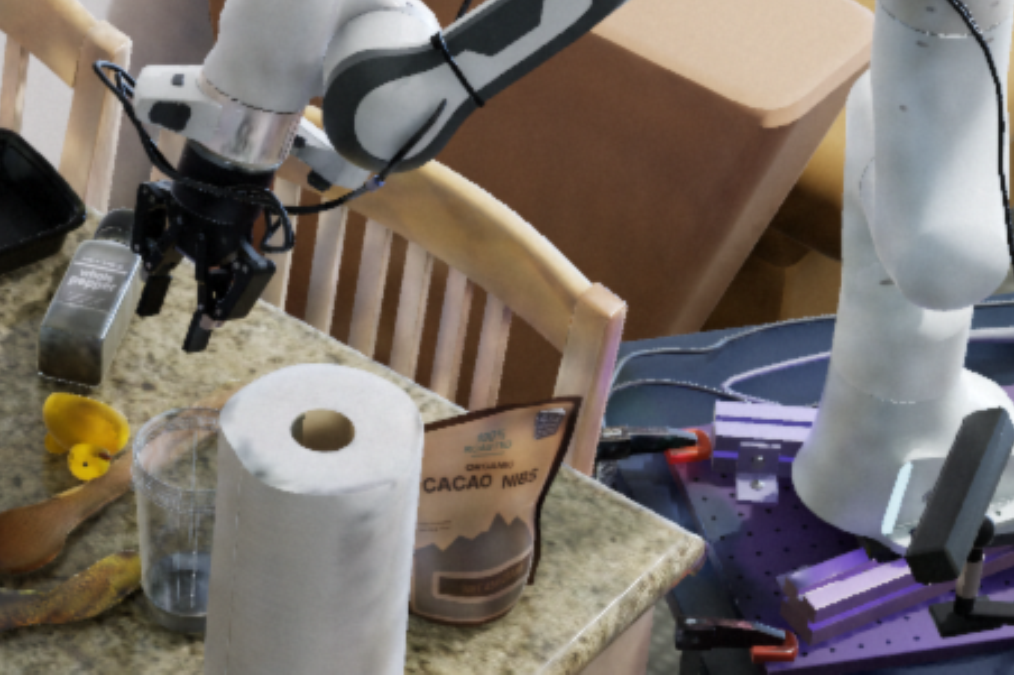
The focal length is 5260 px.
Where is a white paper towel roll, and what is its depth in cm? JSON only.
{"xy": [268, 606], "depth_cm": 385.6}
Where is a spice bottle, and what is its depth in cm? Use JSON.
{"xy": [93, 306], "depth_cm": 427.0}
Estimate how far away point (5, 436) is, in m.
4.223
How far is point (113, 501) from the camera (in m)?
4.172
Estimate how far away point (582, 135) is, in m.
5.250
